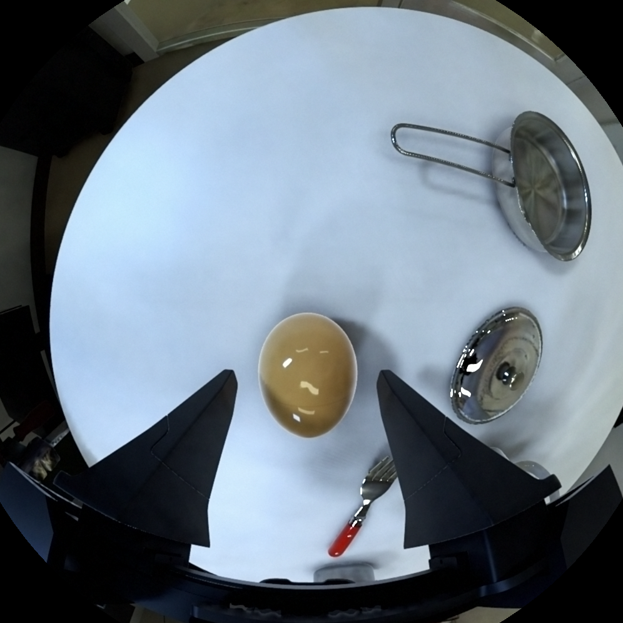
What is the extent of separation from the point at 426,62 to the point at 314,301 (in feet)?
0.580

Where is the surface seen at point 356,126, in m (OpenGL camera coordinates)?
(0.024, 0.099, -0.107)

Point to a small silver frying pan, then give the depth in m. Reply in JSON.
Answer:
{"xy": [556, 192], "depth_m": 0.110}

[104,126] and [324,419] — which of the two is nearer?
[324,419]

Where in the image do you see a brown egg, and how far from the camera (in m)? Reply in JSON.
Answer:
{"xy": [298, 372], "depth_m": 0.092}

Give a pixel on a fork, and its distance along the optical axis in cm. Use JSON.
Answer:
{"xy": [350, 530], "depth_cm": 17.2}

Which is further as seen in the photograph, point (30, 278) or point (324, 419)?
point (30, 278)

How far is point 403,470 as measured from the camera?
70 millimetres

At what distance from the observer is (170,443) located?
52 mm

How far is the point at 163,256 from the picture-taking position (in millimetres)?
122

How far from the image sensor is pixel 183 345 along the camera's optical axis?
0.135 metres

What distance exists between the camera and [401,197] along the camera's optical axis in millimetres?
117

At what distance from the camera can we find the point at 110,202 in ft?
0.369

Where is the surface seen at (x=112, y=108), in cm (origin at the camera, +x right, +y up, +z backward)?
(-82.2, 84.5, -55.2)

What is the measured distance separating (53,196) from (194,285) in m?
1.573

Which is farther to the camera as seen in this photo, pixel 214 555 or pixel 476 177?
pixel 214 555

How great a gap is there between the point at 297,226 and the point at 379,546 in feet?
1.160

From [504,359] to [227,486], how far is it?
23.3cm

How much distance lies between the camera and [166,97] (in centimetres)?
9.7

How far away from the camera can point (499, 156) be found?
0.320 feet
